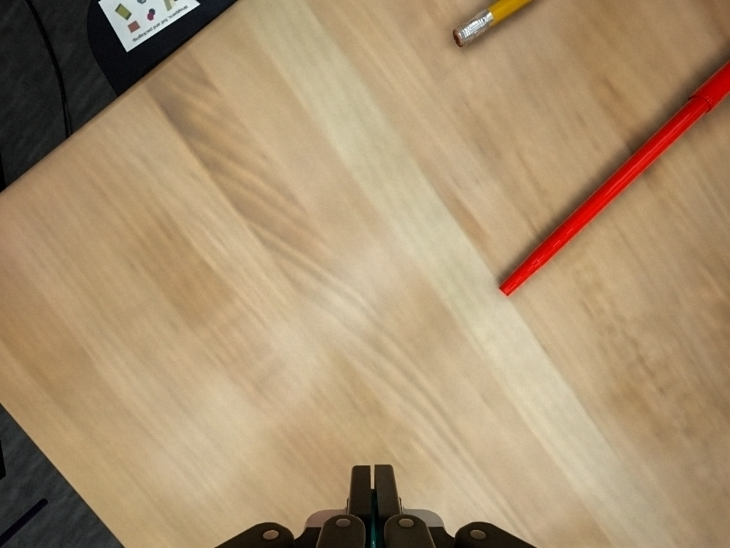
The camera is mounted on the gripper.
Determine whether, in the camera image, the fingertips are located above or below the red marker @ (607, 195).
below

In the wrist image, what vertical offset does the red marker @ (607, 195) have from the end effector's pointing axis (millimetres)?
up 116

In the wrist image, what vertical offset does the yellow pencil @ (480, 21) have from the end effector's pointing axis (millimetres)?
up 187

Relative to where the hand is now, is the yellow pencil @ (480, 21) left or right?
right

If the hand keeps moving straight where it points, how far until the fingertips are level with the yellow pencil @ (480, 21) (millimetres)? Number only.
10

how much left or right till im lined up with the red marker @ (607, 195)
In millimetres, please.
right 102

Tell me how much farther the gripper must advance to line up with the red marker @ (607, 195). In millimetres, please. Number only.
20

